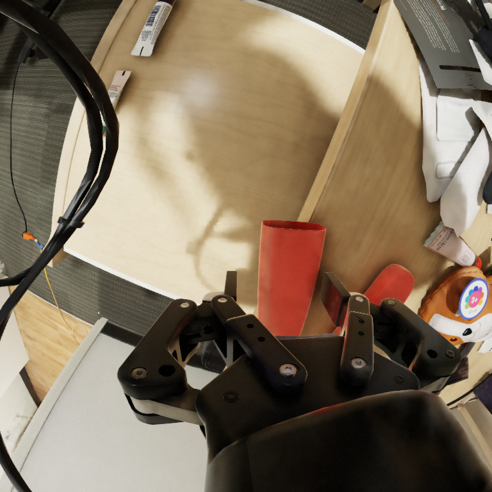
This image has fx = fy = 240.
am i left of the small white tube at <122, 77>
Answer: Nope.
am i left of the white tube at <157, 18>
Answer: Nope.
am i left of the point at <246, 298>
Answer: Nope.
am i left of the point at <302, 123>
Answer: Yep.
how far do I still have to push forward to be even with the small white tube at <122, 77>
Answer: Roughly 0.064 m.
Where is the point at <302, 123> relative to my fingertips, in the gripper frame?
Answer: Go 0.030 m to the right, 0.125 m up and 0.074 m forward.
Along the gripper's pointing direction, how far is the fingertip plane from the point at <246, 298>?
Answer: Looks like 0.085 m.
